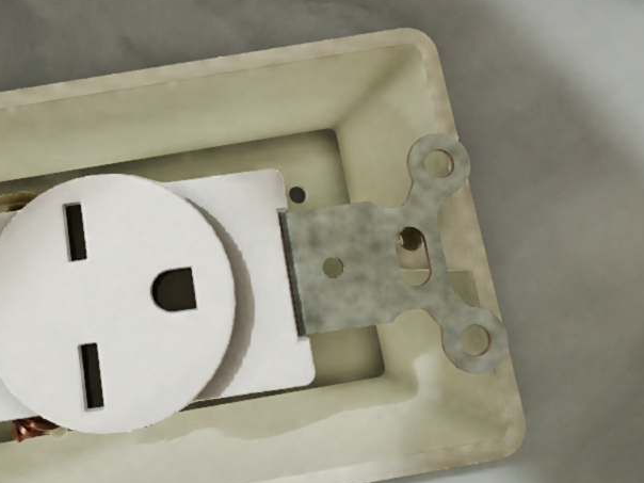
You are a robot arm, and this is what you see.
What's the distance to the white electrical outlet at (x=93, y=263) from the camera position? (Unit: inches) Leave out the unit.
3
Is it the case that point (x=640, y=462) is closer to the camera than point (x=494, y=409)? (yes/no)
No.
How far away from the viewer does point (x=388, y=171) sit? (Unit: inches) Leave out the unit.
5
